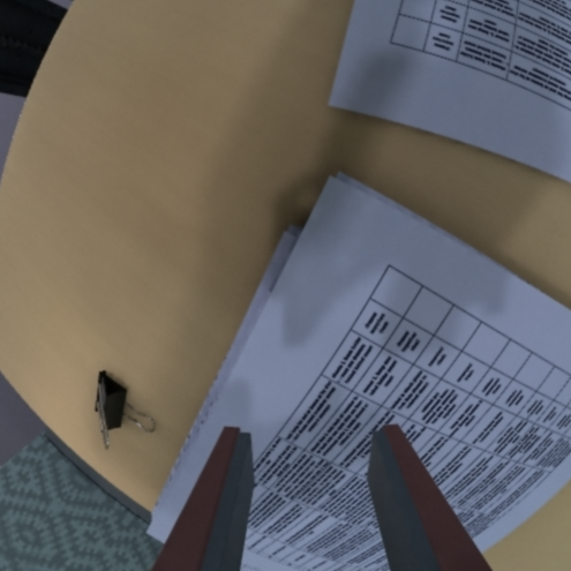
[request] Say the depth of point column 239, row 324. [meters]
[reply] I'd say 0.165 meters.
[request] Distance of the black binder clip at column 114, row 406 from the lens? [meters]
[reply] Roughly 0.195 meters from the viewpoint.
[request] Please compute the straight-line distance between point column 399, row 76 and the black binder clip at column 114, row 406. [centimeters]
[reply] Close to 24.5 centimeters.
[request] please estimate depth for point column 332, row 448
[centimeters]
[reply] 15.3 centimeters or so.
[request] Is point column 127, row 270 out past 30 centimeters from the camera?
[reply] no
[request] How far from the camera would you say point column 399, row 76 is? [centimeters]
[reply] 11.4 centimeters.
